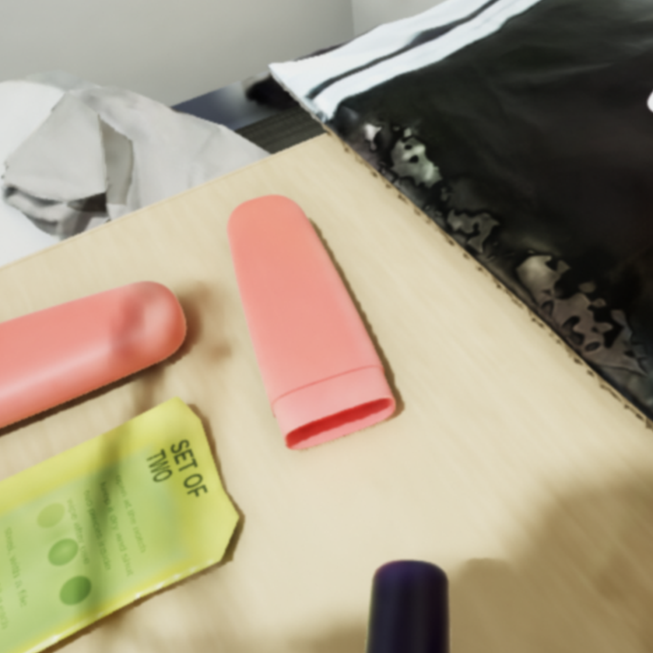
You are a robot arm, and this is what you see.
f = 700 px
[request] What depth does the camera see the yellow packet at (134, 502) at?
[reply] approximately 239 mm
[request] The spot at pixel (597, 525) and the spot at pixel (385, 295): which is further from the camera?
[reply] the spot at pixel (385, 295)
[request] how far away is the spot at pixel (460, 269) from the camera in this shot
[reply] approximately 296 mm
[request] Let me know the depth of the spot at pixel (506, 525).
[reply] approximately 228 mm
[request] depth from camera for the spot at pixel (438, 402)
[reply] approximately 259 mm
